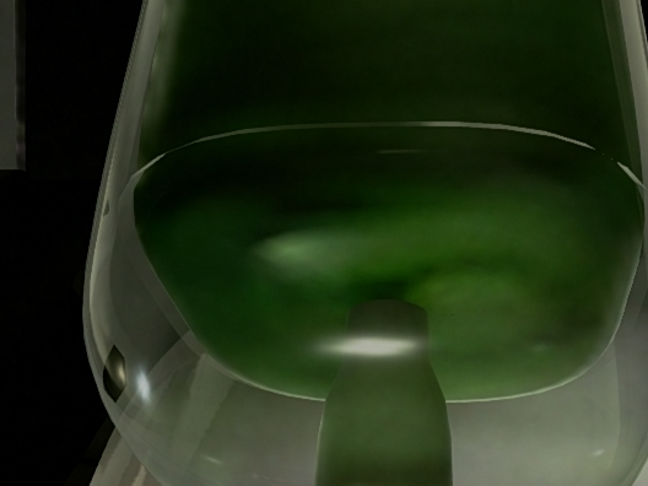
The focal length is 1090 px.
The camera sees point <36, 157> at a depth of 33.7 cm.
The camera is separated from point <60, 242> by 9.4 cm.
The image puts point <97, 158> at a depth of 33.0 cm.
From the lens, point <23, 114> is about 31.6 cm away.
